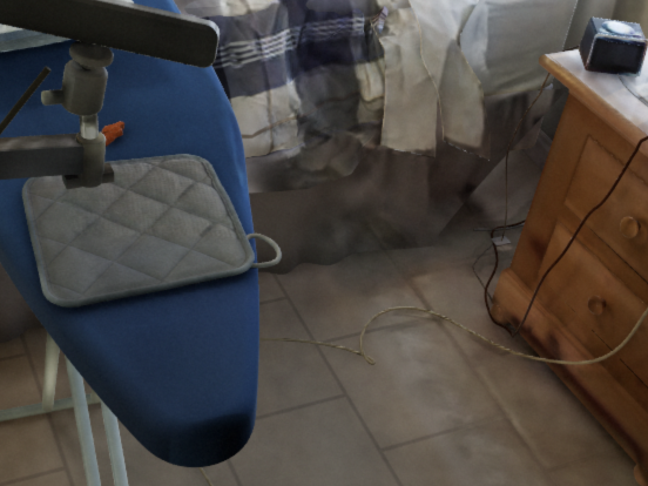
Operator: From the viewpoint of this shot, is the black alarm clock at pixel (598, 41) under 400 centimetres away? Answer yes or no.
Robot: yes
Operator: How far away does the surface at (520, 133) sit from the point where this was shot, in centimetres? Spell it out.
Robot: two hundred forty-eight centimetres
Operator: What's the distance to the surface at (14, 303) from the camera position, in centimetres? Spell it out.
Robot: two hundred twelve centimetres
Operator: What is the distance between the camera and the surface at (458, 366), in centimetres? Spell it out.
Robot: two hundred twenty-six centimetres
